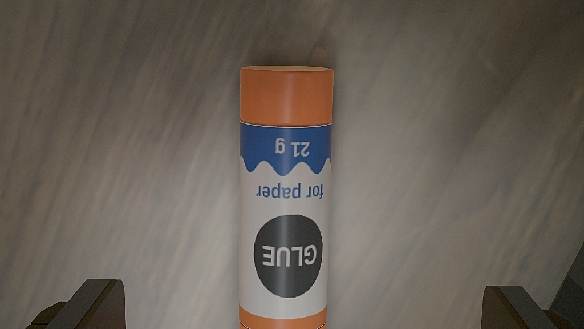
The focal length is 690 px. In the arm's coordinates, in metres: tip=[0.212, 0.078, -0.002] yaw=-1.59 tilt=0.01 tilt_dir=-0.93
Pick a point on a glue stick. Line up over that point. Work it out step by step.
Glue stick: pixel (294, 299)
Spot straight below the gripper: (300, 243)
Error right in the picture ≈ -0.002 m
Error up in the picture ≈ -0.017 m
Picture right, in the arm's axes = (cos(yaw), sin(yaw)) = (cos(-1.59), sin(-1.59)) = (-0.019, -1.000)
Picture up, in the arm's axes = (-sin(yaw), cos(yaw)) = (1.000, -0.019)
Move = error right × picture right + error up × picture up = -0.002 × (-0.019, -1.000) + (-0.017) × (1.000, -0.019) = (-0.017, 0.002) m
Target = tip + move = (0.212, 0.078) + (-0.017, 0.002) = (0.195, 0.080) m
Length of the move = √((-0.017)² + 0.002²) = 0.017 m
Lined up to begin with (within 0.02 m)? 0.017 < 0.02, so yes
